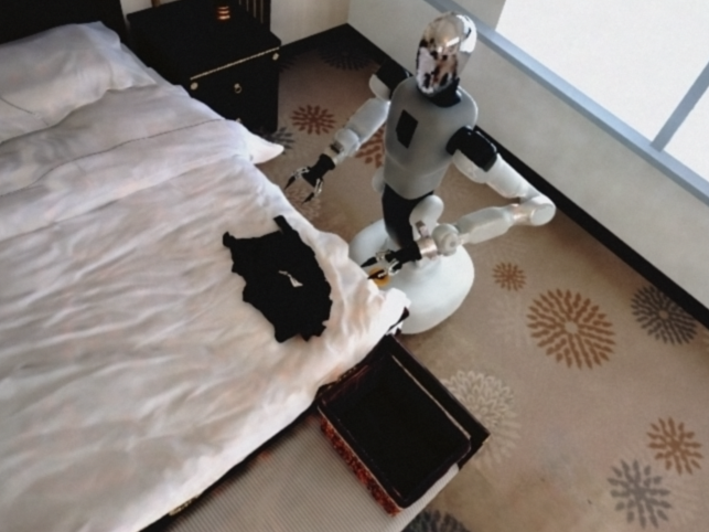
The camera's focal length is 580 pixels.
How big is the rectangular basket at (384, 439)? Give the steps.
Actual size ≈ 42.2 cm
Edges: (341, 379), (434, 483)
Size in the image = sqrt((434 - 341)^2 + (483 - 379)^2) = 140 px
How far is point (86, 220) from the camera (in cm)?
208.0
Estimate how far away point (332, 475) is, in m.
1.885
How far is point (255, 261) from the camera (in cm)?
208.8
